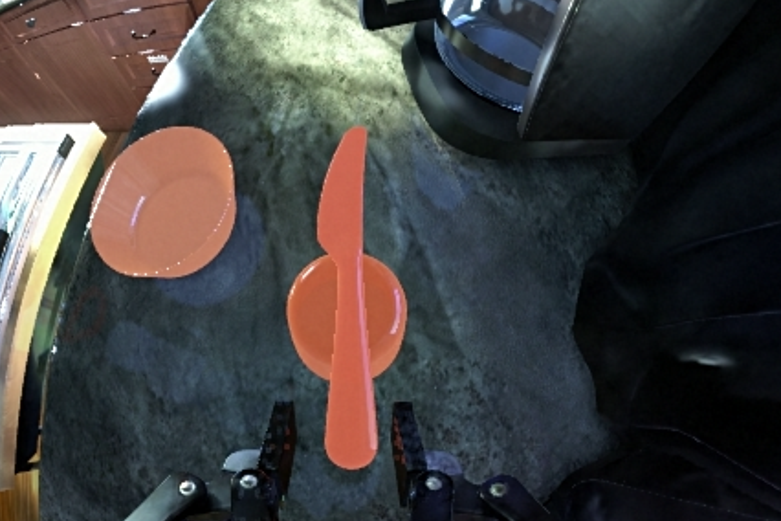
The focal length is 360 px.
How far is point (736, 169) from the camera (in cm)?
17.4
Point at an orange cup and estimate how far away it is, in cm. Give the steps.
Pixel: (305, 305)
Endpoints: (287, 317), (335, 317)
Span in the image = 335 − 287 = 48 px
Real span ≈ 2.2 cm
Depth = focal length × real span / span in the image = 360 × 2.2 / 48 = 16.5 cm
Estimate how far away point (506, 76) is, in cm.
22.7
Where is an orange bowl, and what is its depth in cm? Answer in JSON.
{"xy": [164, 200], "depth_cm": 27.5}
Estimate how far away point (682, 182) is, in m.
0.249
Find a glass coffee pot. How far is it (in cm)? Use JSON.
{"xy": [508, 10], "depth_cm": 18.2}
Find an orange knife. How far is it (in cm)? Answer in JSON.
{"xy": [351, 356], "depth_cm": 14.9}
